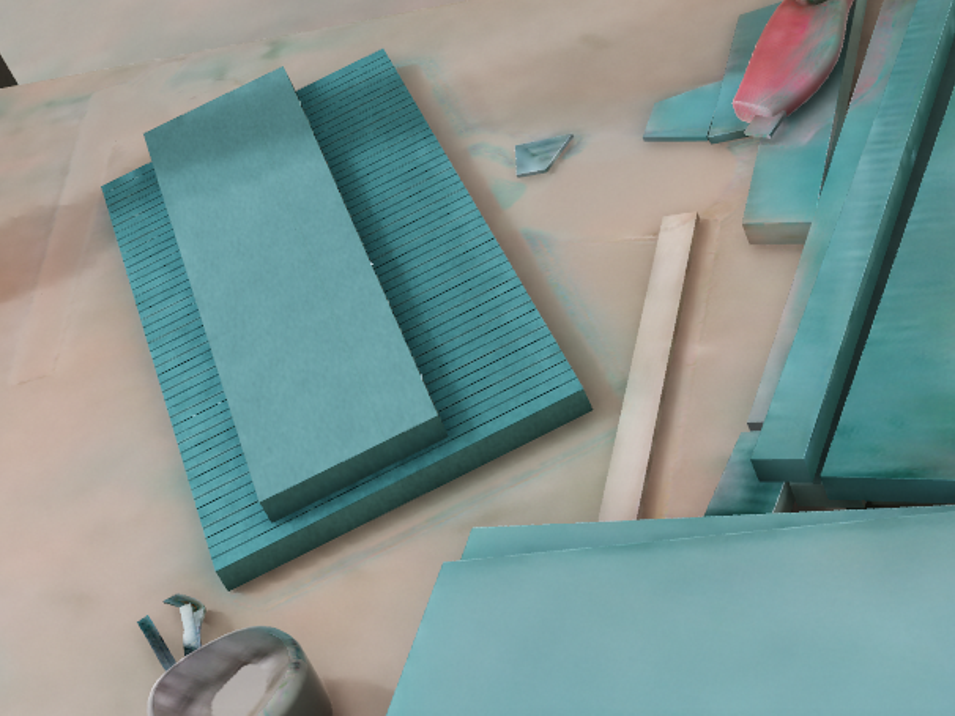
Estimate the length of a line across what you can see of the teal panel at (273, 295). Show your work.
Real span ≈ 10.3 cm
Opposite edges: (203, 327), (368, 254)
Apparent span = √((368 − 203)² + (327 − 254)²) = 180 px
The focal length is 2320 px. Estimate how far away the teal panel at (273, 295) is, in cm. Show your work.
Distance = focal length × real span ÷ apparent span = 2320 × 10.3 ÷ 180 = 132.8 cm
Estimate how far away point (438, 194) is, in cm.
136.2
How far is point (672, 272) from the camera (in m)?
1.250
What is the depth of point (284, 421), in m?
1.225
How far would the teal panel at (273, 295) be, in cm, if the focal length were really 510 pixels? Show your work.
Distance = focal length × real span ÷ apparent span = 510 × 10.3 ÷ 180 = 29.2 cm
